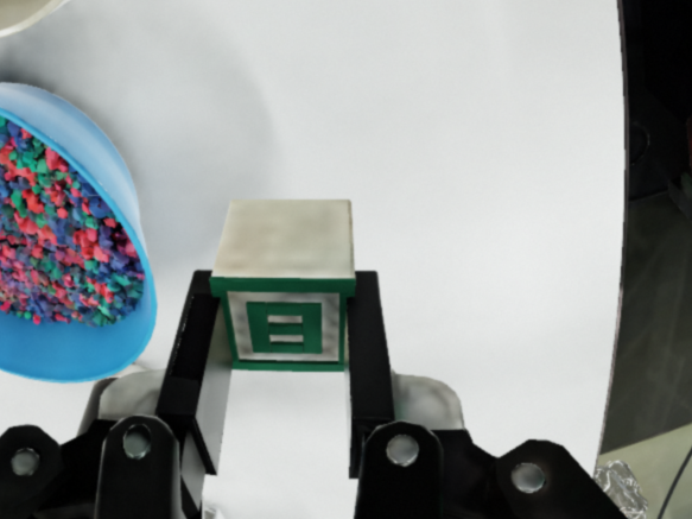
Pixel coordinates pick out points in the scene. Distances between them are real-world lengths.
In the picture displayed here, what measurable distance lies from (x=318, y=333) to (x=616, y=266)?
0.260 m

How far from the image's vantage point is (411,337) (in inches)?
13.52

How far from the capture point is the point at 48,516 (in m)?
0.073

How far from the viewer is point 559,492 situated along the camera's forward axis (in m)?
0.071

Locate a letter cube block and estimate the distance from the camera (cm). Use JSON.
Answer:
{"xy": [264, 282], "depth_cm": 10.3}

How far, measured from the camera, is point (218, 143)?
24.9cm

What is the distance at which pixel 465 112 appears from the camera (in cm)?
24.0

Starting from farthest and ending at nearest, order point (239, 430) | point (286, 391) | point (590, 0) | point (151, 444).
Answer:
point (239, 430) > point (286, 391) > point (590, 0) > point (151, 444)

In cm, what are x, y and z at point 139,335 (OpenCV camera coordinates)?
(-9.8, 3.8, 24.8)

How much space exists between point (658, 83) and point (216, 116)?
3.409ft

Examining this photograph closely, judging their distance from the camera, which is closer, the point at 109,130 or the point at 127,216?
the point at 127,216

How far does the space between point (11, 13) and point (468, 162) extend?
0.206 metres

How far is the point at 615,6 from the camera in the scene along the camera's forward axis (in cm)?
20.3

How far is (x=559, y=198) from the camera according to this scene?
273 mm

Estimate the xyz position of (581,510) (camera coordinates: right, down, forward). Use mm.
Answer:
(33, 37, 68)

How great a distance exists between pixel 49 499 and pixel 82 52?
208 mm

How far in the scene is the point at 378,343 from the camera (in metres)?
0.097

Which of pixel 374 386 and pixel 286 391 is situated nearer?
pixel 374 386
